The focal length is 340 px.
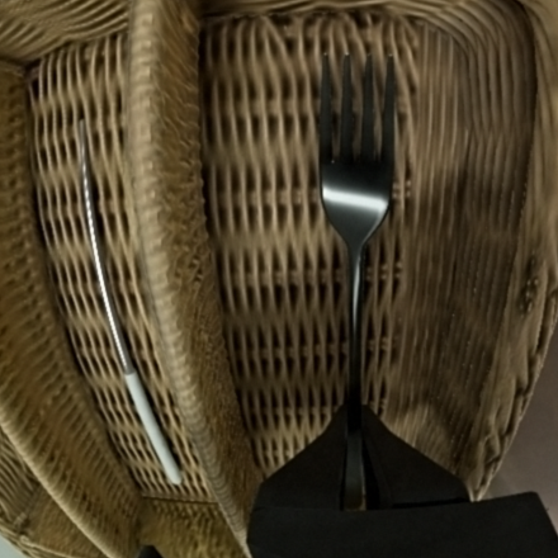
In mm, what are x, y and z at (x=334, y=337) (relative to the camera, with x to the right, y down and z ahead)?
(23, 25, 139)

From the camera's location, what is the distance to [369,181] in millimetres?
106

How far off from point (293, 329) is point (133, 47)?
0.375 feet

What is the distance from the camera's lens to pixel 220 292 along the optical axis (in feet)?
0.44

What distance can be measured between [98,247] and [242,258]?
0.196 feet

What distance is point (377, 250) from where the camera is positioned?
12.3 centimetres

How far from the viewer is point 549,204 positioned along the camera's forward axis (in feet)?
0.20

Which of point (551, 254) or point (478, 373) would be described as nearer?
point (551, 254)

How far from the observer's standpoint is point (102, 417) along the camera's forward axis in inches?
6.41

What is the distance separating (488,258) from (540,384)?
13.4 cm

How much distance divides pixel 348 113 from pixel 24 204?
0.425 ft

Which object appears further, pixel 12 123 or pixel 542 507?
pixel 12 123

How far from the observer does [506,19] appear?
0.06 meters

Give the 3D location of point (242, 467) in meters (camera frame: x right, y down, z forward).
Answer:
(-0.020, 0.087, 0.142)

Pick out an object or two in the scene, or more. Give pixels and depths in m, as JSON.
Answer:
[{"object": "white-handled chopstick", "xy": [136, 382], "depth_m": 0.143}, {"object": "dark metal fork", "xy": [358, 198], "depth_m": 0.110}]

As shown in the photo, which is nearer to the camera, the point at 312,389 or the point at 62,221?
the point at 62,221

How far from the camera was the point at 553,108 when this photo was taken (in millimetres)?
53

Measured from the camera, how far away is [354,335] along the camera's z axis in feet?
0.40
